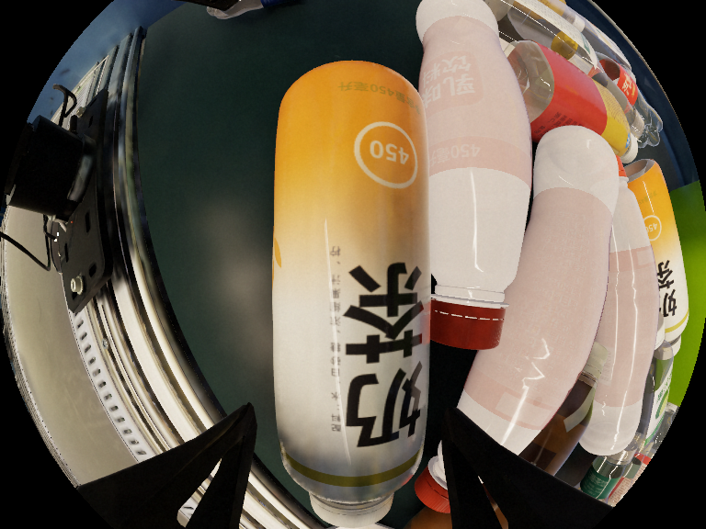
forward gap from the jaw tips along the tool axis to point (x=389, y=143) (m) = 0.005
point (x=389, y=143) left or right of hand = right
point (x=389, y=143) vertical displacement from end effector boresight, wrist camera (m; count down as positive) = -0.101
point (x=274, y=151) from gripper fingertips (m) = 0.137
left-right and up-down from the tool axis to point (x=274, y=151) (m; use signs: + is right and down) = -0.042, -0.112
